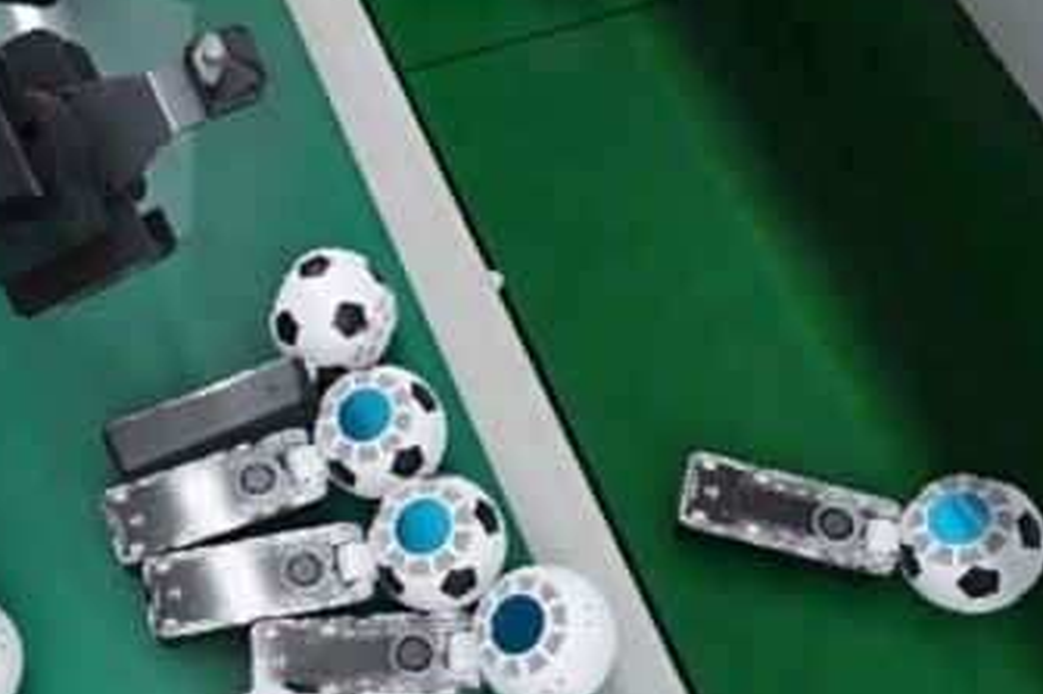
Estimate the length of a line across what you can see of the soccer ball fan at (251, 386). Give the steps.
Actual span ≈ 15.7 cm
Edges: (144, 479), (382, 274)
Span in pixels = √((382 − 144)² + (479 − 274)²) = 314 px
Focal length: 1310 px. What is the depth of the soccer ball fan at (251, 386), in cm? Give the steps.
Distance from the camera = focal length × actual span ÷ span in pixels = 1310 × 15.7 ÷ 314 = 65.5 cm
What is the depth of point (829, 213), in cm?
75.8
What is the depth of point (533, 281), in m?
0.73
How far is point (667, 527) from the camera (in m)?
0.67
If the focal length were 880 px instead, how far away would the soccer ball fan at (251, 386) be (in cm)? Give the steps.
Distance from the camera = focal length × actual span ÷ span in pixels = 880 × 15.7 ÷ 314 = 44.0 cm
